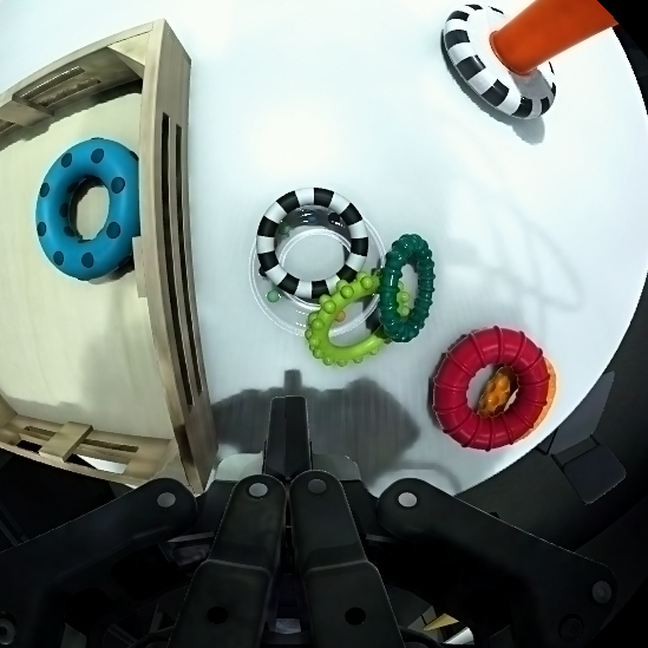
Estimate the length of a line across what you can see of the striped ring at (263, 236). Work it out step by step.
Physical size ≈ 5.9 cm
Edges: (256, 243), (368, 243)
Size in pixels = 368 - 256 = 112 px
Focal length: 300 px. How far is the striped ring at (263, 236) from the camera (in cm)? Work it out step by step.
Distance = focal length * physical size / size in pixels = 300 * 5.9 / 112 = 15.8 cm
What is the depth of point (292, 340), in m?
0.203
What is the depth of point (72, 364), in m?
0.208
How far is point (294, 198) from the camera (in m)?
0.147
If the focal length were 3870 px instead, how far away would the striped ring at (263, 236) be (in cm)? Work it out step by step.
Distance = focal length * physical size / size in pixels = 3870 * 5.9 / 112 = 203.9 cm
